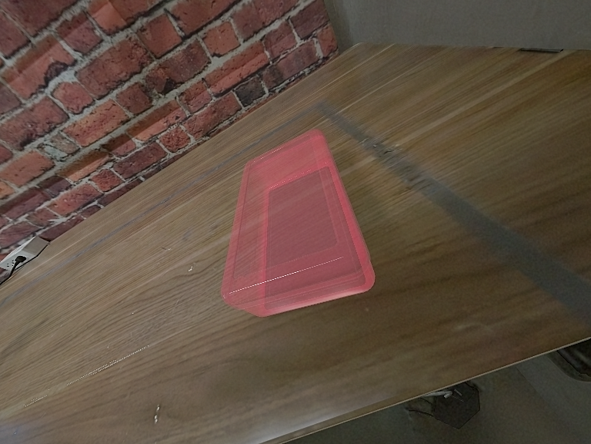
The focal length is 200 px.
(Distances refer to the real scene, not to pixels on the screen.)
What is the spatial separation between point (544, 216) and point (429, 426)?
892mm

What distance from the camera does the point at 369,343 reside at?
14.4 cm

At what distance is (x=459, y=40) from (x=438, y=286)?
0.428 m

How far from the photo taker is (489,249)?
147 millimetres

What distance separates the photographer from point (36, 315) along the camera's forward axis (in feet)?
1.402

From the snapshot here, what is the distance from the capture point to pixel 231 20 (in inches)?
21.33

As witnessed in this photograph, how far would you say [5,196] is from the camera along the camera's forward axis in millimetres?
671

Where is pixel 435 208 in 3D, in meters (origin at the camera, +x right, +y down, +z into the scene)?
(0.127, -0.012, 0.184)

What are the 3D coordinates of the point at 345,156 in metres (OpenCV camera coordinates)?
(0.071, -0.093, 0.291)

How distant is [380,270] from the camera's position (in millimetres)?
172

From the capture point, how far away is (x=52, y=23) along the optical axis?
0.455 m

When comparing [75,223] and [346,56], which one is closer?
[346,56]

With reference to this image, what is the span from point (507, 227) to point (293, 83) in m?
0.687

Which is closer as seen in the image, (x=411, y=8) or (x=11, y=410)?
(x=11, y=410)

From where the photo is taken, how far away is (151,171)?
0.713 m

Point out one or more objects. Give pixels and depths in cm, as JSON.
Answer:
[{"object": "pink container", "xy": [295, 237], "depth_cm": 15.8}, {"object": "white power socket box", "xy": [18, 261], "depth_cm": 71.9}]

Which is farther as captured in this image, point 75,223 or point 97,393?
point 75,223

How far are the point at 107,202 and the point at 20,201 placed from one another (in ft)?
0.824
